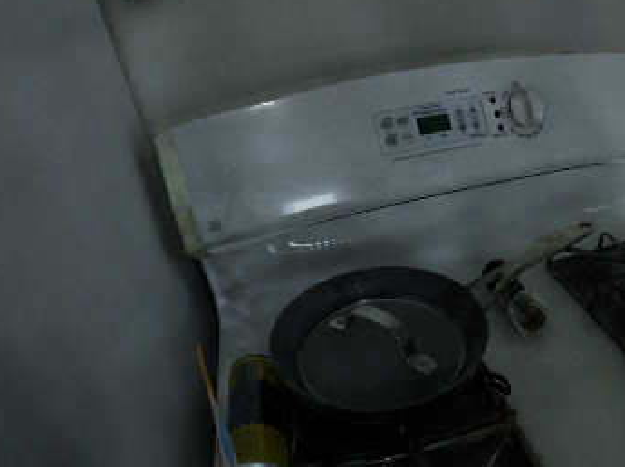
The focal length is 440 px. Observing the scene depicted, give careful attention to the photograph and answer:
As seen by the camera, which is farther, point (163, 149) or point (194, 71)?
point (194, 71)

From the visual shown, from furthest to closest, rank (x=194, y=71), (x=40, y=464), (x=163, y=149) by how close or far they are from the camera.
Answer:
(x=194, y=71), (x=163, y=149), (x=40, y=464)

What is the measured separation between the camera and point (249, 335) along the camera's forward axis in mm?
559

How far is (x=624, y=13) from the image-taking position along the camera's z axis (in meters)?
0.72

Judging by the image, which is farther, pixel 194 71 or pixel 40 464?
pixel 194 71

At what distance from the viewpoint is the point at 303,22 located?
65.8 cm

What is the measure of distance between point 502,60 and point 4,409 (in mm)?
622

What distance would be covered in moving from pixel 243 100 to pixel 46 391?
58.0 cm

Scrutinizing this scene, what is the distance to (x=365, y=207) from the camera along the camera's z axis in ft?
1.76

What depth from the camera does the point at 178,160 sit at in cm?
49.8

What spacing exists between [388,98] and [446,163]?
0.10 m

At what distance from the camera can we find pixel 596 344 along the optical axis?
427mm

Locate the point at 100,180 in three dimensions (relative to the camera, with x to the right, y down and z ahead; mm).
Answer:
(-191, -54, 371)

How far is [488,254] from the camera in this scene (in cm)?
61.3

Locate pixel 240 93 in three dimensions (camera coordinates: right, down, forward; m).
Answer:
(-0.110, -0.229, 0.687)

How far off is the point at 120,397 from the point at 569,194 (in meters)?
0.66

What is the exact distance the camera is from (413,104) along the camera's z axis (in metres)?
0.52
